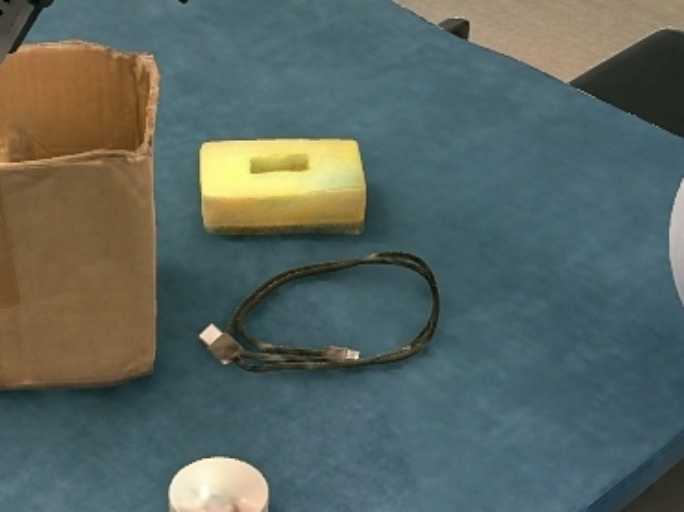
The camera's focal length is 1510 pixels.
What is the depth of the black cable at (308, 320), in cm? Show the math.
Physical span ≈ 15.3 cm
Endpoints: (199, 339), (439, 298)
Span in pixels = sqrt((439 - 199)^2 + (339 - 298)^2) = 243 px
Depth = focal length * physical span / span in pixels = 1510 * 15.3 / 243 = 95.1 cm
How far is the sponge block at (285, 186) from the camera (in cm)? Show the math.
Physical span ≈ 11.0 cm
Endpoints: (201, 186), (365, 186)
Span in pixels = 365 - 201 = 164 px
Depth = focal length * physical span / span in pixels = 1510 * 11.0 / 164 = 101.3 cm
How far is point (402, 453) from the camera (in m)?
0.867
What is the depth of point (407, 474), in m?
0.854
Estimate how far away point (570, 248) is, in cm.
103.4
